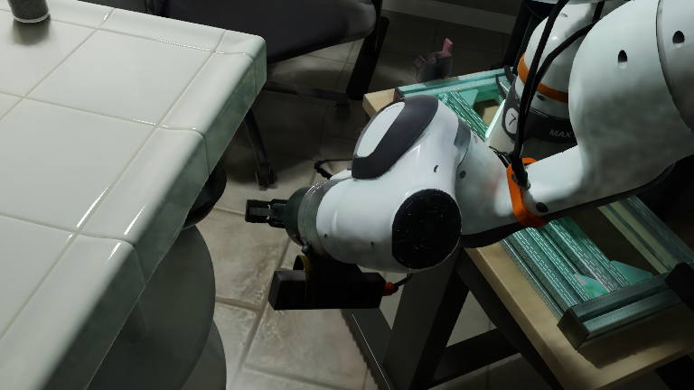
Of the spot at pixel (x=432, y=293) and the spot at pixel (x=349, y=139), the more remote from the camera is the spot at pixel (x=349, y=139).
The distance between the lens and the spot at pixel (x=252, y=287) is 1576 mm.
The range from the camera to the spot at pixel (x=593, y=370) is 679 mm.
